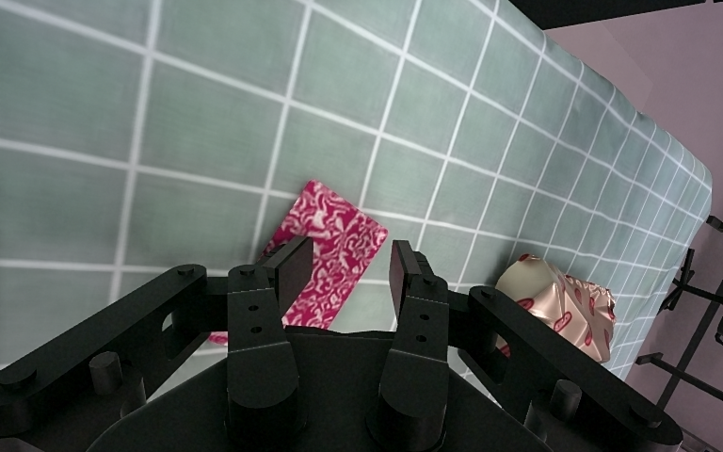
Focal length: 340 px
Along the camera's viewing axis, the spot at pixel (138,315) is 8.5 cm out.
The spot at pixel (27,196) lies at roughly 10.6 cm from the camera.
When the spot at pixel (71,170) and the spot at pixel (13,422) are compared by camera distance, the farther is the spot at pixel (71,170).
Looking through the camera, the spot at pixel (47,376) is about 6.5 cm away.
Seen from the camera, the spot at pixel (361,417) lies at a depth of 6.3 cm.
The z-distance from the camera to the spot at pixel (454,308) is 10.9 cm.
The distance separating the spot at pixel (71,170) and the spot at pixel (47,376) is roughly 7.3 cm.
